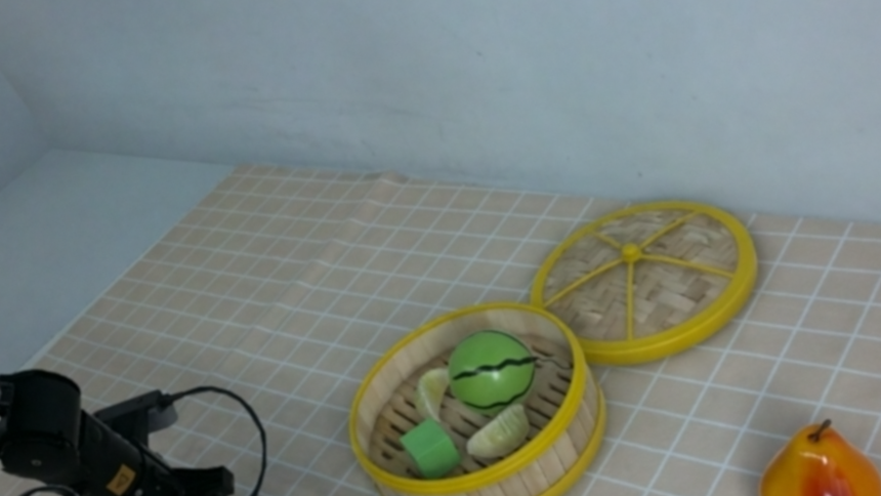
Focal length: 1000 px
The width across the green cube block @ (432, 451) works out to 0.038 m.
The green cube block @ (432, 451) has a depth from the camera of 0.841 m.
